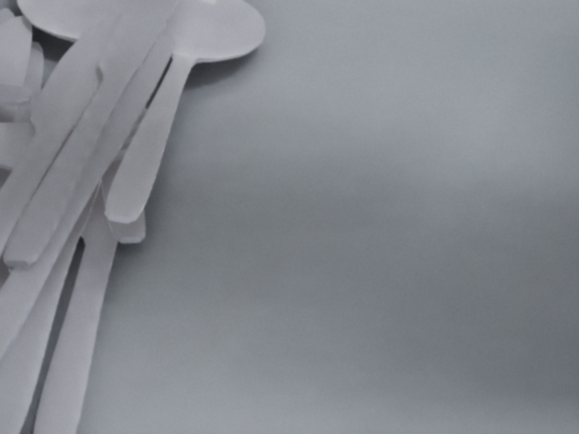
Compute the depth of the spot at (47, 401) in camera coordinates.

69.6 centimeters.

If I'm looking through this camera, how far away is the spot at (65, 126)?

78.4 centimeters.

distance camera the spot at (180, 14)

85.7 centimeters.

